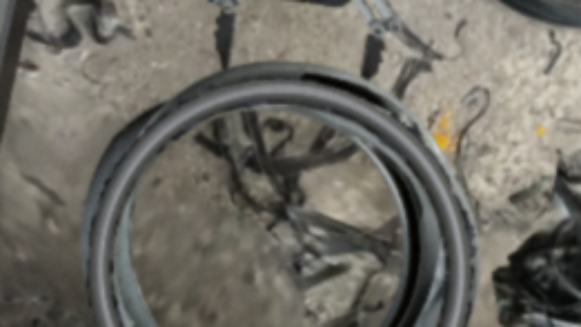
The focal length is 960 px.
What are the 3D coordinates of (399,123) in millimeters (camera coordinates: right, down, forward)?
(72, -27, 645)

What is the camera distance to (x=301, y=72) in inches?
27.87

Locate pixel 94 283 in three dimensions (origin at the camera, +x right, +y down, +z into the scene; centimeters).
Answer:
(-12.9, 7.9, 62.5)

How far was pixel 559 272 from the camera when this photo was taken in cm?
79.9

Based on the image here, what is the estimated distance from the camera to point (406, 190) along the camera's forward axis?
0.766 m

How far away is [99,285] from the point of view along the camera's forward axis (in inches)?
24.60

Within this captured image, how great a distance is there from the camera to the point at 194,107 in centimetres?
63.8

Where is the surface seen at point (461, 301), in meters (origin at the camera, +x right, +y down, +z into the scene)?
(0.111, 0.089, 0.629)

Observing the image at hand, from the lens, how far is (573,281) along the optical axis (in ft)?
2.630

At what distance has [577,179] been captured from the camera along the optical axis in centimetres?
83.4

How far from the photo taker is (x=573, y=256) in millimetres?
817

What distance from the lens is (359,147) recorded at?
32.53 inches
